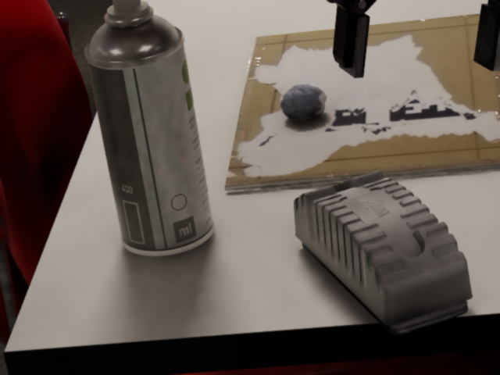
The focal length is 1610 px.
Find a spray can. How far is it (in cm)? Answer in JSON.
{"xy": [162, 130], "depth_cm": 104.9}
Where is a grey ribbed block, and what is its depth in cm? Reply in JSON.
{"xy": [374, 256], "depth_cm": 95.7}
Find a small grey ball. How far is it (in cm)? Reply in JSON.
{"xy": [312, 99], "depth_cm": 123.3}
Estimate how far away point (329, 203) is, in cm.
101.3
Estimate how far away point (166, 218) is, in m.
1.075
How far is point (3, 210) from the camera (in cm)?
138.2
